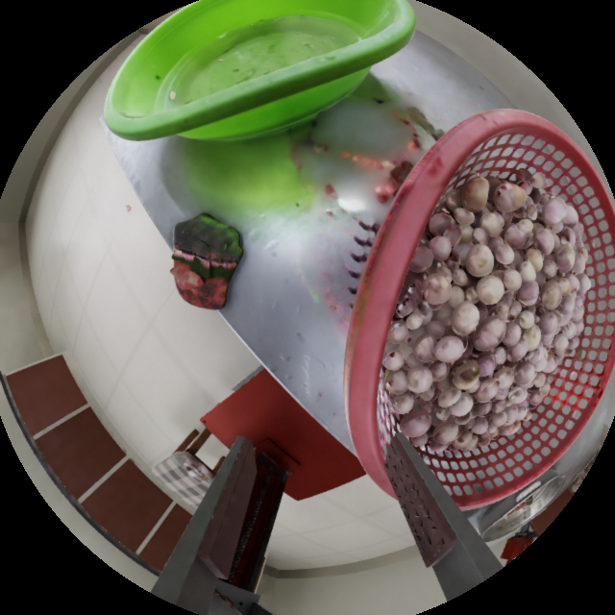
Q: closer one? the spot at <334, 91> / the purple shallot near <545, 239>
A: purple shallot near <545, 239>
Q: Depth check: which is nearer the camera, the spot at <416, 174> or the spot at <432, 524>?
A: spot at <432, 524>
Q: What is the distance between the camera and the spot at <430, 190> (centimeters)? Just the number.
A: 8.0
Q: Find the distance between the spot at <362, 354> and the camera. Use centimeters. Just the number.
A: 10.0
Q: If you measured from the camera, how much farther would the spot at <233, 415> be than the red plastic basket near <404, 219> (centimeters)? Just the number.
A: 59.9
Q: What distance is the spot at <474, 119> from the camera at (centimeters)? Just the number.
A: 6.7
